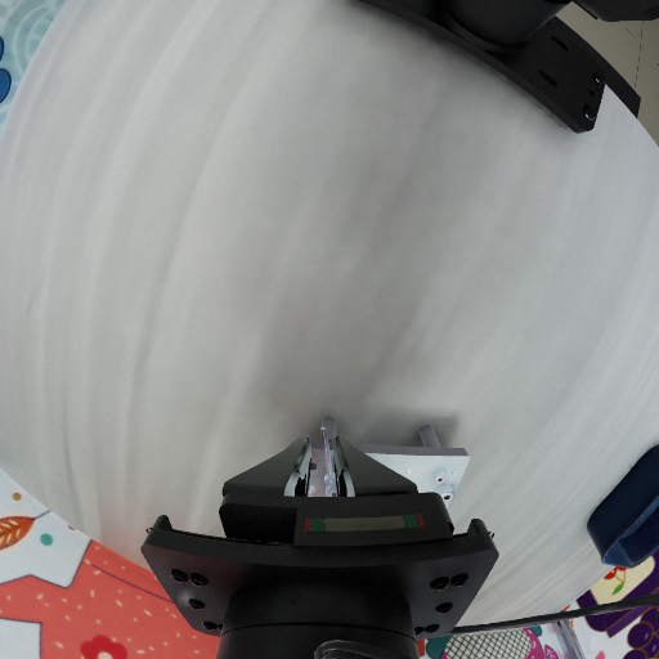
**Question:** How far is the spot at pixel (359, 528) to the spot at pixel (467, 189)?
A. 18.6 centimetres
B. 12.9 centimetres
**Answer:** A

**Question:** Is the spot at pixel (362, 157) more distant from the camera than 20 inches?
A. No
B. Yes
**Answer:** A

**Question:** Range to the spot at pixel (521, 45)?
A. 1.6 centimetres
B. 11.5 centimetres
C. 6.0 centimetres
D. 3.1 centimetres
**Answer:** B

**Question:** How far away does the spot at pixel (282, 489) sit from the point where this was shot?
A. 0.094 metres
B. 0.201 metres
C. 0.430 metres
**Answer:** A

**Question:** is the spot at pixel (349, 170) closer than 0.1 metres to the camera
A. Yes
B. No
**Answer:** B

